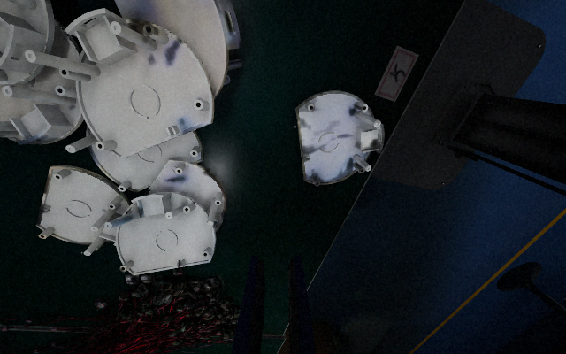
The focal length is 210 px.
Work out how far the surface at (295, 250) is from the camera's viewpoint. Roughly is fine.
Looking through the camera, the surface at (295, 250) is about 25 cm away.
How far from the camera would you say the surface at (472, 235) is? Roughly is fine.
The distance from the camera to the surface at (472, 235) is 151 cm.
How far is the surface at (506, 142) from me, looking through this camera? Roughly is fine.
The depth of the surface at (506, 142) is 54 cm.
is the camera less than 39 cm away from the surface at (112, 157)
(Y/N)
Y.
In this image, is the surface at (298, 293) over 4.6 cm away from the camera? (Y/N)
Y.
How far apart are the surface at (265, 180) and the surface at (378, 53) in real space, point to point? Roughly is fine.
The direct distance between the surface at (265, 180) and the surface at (378, 53) works out to 14 cm.
